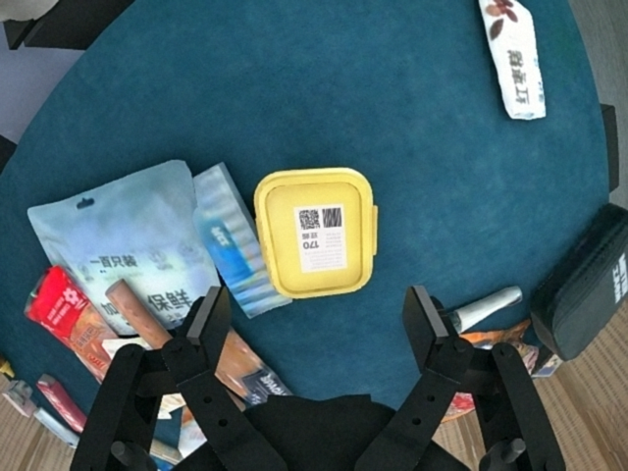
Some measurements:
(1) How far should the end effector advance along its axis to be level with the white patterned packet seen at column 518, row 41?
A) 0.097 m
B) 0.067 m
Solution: A
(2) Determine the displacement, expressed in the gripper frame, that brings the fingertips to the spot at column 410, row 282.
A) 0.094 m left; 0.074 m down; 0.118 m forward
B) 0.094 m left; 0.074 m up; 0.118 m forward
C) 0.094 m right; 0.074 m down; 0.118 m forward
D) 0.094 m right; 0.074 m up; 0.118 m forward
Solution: C
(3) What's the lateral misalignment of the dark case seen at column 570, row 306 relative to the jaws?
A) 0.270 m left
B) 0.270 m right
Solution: B
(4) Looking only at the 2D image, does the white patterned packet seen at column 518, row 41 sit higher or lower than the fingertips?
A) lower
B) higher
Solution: B
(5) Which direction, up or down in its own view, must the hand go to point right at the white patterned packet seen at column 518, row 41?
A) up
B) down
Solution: A
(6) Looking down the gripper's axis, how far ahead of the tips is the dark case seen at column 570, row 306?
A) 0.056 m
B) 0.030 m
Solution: A
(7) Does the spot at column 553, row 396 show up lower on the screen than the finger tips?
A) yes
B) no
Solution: A
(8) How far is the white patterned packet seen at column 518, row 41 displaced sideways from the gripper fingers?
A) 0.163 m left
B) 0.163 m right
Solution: B
